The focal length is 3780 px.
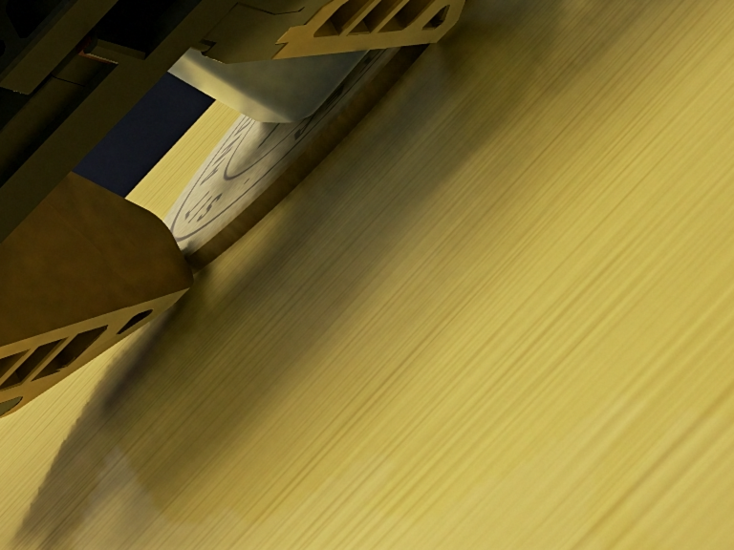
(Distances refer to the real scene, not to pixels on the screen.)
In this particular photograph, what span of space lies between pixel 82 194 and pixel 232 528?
16.5 cm

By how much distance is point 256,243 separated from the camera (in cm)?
56.4

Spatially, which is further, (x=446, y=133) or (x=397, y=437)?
(x=446, y=133)

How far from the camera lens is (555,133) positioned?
0.439 meters

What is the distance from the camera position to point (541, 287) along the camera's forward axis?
1.267 ft

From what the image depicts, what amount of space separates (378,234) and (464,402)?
0.362ft

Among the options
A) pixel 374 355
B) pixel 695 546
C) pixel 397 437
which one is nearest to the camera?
pixel 695 546

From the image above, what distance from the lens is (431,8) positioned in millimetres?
543

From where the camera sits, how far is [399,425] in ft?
1.291

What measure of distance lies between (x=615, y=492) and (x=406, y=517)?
5.5 cm

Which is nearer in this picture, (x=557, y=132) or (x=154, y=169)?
(x=557, y=132)

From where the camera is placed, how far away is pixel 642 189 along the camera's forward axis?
0.381 meters

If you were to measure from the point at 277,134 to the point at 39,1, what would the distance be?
123mm

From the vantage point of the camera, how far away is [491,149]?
464 millimetres

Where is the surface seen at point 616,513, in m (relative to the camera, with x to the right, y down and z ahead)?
(0.020, 0.019, 0.304)

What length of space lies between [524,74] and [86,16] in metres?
0.056

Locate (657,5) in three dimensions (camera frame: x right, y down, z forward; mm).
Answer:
(34, -32, 445)

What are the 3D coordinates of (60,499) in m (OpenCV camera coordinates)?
(-0.044, 0.032, 0.539)

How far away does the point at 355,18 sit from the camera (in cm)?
52.0

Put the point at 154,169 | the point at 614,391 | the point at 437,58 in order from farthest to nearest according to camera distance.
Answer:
the point at 154,169 > the point at 437,58 > the point at 614,391

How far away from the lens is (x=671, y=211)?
0.364 meters

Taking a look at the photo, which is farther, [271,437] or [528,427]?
[271,437]

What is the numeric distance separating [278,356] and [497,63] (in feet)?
0.180
